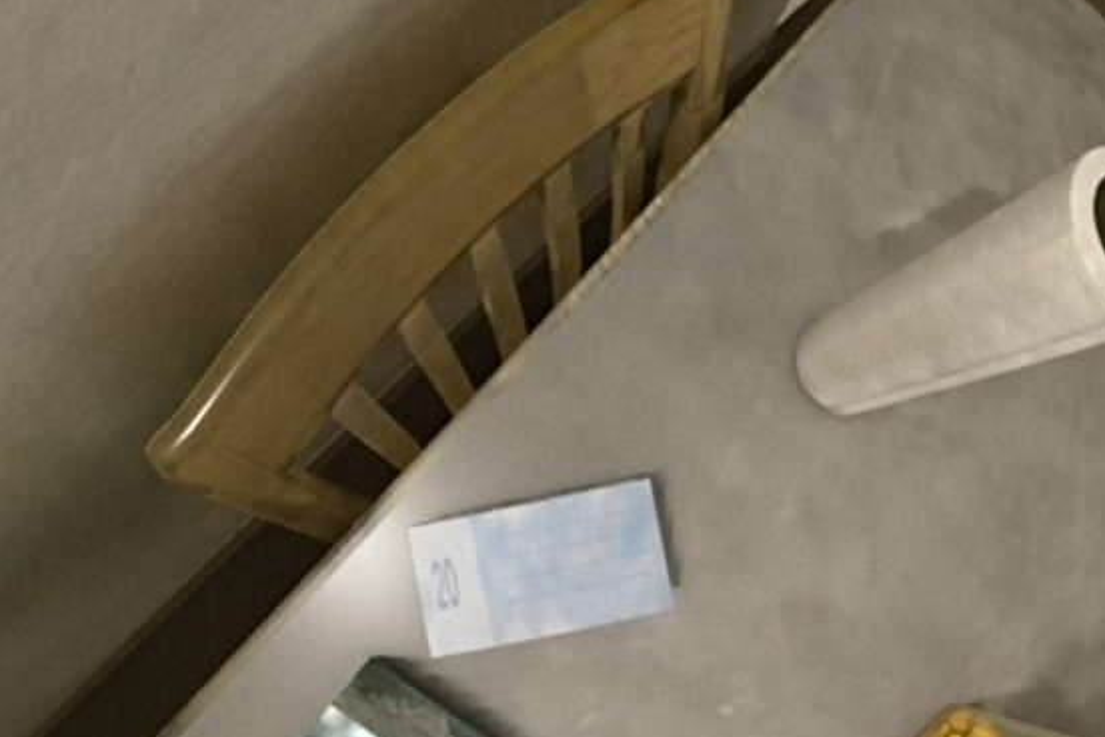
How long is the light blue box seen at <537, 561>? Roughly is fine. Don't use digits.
thirteen centimetres

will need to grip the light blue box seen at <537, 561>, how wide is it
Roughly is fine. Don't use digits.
seven centimetres

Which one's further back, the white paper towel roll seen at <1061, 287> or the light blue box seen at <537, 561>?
the light blue box

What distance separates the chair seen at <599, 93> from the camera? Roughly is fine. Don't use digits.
forty-three centimetres

